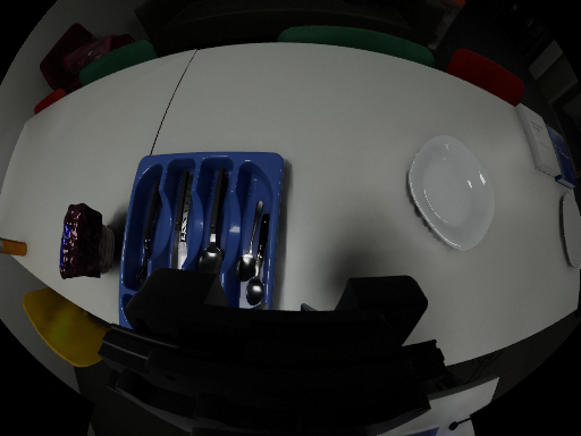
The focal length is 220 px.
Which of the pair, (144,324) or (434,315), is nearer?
(144,324)

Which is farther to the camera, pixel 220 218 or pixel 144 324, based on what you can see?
pixel 220 218

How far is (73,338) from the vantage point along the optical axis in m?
0.361

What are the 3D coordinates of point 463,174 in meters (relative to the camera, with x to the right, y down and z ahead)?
(0.366, -0.092, 0.358)

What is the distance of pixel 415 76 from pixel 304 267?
0.545m

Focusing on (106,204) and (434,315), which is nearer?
(434,315)

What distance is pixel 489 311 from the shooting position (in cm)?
30.6

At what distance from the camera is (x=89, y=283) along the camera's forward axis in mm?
345

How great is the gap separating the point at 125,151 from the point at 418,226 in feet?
2.136

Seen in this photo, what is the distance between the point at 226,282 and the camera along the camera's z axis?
0.301 m

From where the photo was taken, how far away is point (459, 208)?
0.349 meters

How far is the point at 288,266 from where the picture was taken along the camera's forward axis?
13.61 inches

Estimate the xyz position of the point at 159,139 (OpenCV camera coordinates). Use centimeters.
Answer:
(-29.0, -17.4, 40.5)

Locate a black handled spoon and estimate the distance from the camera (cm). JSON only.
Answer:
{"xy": [213, 261], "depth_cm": 33.8}

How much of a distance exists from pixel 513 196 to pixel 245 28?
5.756ft

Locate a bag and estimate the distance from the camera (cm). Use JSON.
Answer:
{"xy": [84, 256], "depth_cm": 25.2}

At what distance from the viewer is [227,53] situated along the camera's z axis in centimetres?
45.3

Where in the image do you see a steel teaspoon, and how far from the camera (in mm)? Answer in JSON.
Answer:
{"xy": [247, 266], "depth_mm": 343}

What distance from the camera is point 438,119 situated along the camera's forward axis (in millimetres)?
395

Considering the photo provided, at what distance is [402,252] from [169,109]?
578mm

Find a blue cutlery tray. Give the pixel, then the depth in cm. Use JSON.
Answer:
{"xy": [259, 178], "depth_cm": 37.1}
